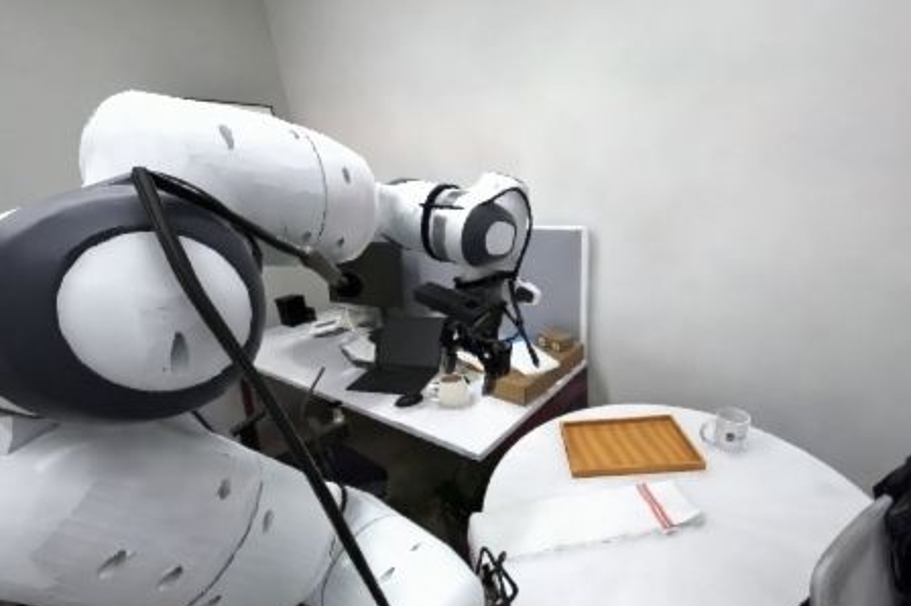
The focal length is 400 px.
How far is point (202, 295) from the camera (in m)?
0.154
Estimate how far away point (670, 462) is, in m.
1.082
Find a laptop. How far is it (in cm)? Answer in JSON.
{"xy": [403, 354], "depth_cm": 177.6}
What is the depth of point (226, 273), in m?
0.191
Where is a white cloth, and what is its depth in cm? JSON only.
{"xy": [562, 521], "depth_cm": 92.2}
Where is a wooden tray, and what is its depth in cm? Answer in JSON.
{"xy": [598, 446], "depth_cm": 116.5}
